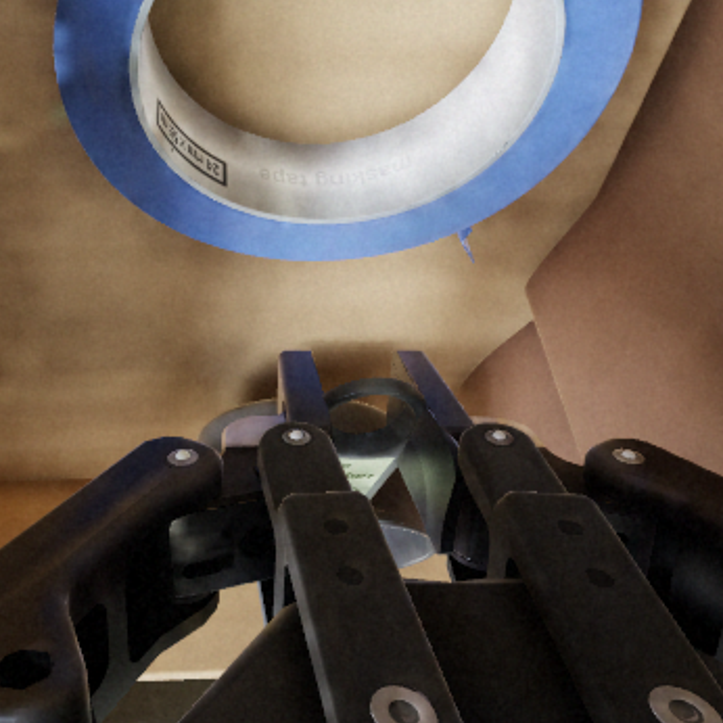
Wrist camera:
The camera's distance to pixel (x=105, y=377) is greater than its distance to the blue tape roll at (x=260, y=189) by 9.0 cm.
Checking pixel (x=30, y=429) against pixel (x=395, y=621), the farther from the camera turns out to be pixel (x=30, y=429).
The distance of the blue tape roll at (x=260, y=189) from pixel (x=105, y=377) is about 12.0 cm.
